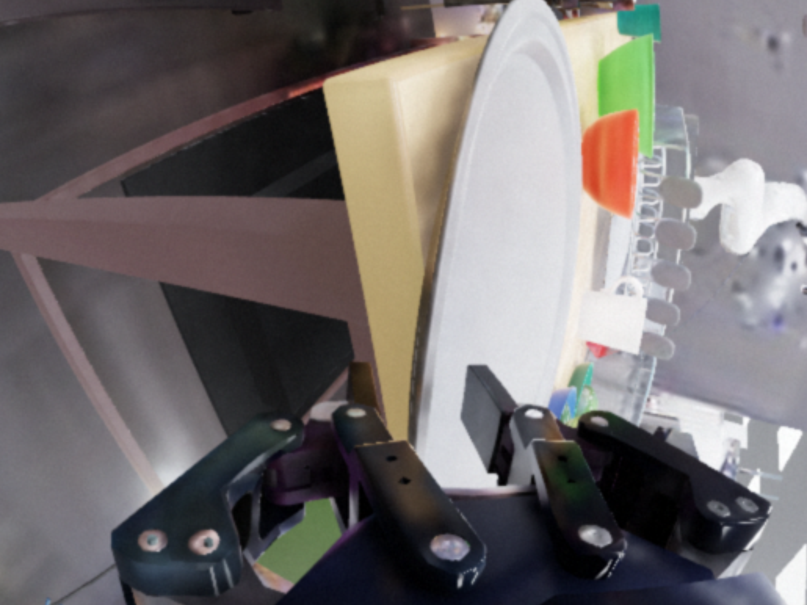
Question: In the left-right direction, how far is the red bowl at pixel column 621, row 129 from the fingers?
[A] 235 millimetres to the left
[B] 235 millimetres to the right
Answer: B

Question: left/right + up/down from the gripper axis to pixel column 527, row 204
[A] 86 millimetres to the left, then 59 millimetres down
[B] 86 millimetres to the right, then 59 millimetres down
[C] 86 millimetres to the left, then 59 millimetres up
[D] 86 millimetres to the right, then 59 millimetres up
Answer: D

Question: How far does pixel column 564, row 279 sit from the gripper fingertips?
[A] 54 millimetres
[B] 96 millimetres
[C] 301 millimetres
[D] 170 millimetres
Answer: C

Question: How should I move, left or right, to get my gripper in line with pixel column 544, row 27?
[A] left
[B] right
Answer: B

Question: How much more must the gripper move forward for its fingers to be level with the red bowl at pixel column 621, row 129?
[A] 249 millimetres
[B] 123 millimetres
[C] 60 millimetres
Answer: A

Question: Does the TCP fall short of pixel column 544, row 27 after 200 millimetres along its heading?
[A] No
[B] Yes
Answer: A

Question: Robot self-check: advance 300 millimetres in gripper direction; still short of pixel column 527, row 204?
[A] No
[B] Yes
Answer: A

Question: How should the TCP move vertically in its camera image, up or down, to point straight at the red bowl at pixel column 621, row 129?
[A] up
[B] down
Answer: A

